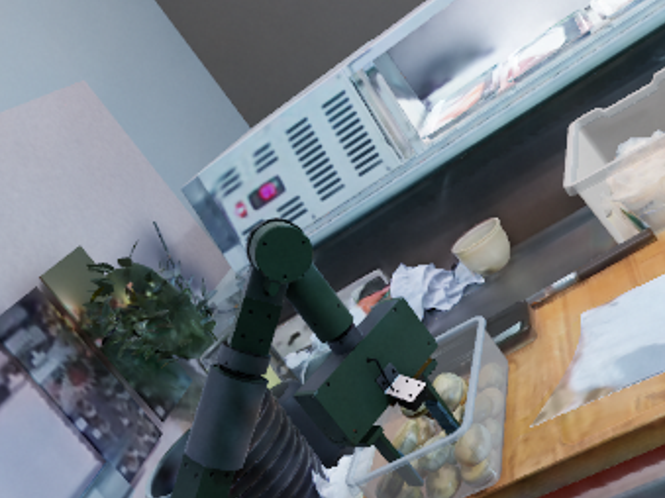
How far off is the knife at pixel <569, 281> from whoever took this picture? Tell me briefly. Depth: 1.1 m.
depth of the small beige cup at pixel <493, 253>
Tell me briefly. About 1.4 m.
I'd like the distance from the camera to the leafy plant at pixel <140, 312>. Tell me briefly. 1.4 m from the camera.
